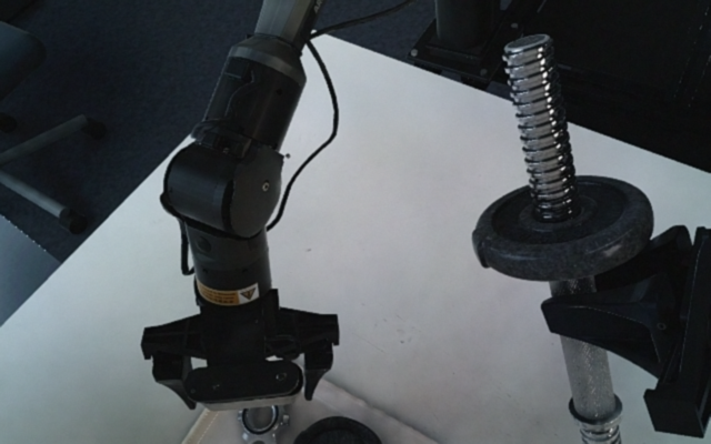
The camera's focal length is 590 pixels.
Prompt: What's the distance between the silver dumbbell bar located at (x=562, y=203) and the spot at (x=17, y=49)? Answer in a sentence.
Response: The spot at (x=17, y=49) lies at a distance from the silver dumbbell bar located at (x=562, y=203) of about 156.2 cm.

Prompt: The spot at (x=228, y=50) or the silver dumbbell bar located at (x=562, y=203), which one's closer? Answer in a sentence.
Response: Of the silver dumbbell bar located at (x=562, y=203) and the spot at (x=228, y=50), the lower depth value goes to the silver dumbbell bar located at (x=562, y=203).

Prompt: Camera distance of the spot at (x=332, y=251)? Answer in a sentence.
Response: The spot at (x=332, y=251) sits 69.5 cm from the camera.

